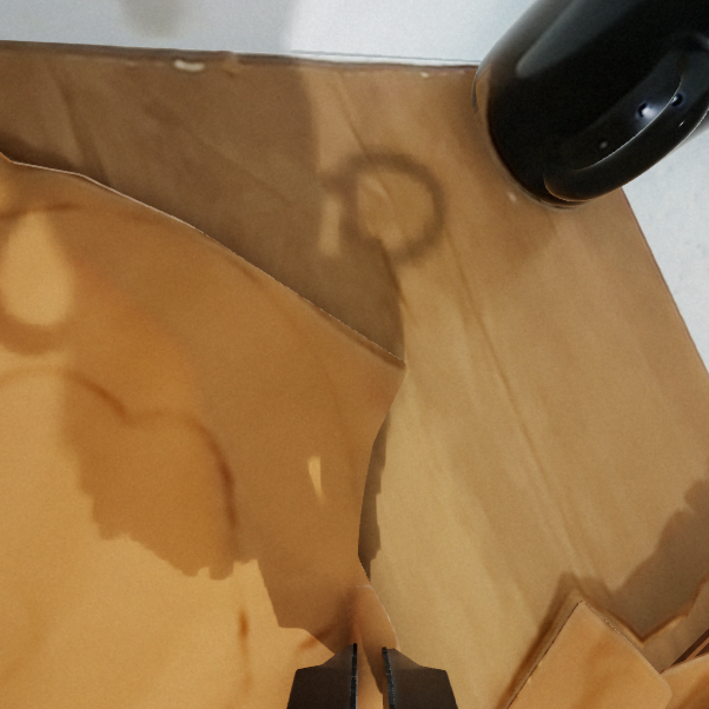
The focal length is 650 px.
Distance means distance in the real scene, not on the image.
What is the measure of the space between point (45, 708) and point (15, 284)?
0.10m

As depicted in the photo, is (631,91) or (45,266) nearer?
(45,266)

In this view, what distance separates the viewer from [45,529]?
0.16 metres

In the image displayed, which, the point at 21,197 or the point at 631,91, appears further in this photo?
the point at 631,91

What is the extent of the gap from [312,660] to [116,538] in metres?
0.06

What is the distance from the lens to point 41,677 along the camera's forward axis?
0.481ft

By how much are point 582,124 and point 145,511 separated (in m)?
0.20

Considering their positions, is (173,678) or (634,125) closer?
(173,678)

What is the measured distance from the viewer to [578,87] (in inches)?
9.39

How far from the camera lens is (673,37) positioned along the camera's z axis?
0.21m

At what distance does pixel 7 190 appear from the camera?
176 millimetres

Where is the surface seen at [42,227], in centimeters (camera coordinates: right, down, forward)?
(-8.4, -3.4, 17.7)

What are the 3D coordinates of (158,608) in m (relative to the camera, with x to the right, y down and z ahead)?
(-0.048, 0.063, 0.163)

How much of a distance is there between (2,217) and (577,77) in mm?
197

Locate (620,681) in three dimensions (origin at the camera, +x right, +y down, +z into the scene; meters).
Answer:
(0.084, 0.104, 0.208)

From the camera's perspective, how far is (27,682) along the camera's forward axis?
0.14 m

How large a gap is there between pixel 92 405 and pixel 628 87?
0.20 m

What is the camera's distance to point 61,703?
5.79 inches

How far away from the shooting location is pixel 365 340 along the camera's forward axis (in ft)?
0.71

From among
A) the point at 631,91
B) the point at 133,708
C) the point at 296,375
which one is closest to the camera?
the point at 133,708

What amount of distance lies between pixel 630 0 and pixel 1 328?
217 mm

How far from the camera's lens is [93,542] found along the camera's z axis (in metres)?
0.16

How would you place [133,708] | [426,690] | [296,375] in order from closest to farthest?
[426,690]
[133,708]
[296,375]
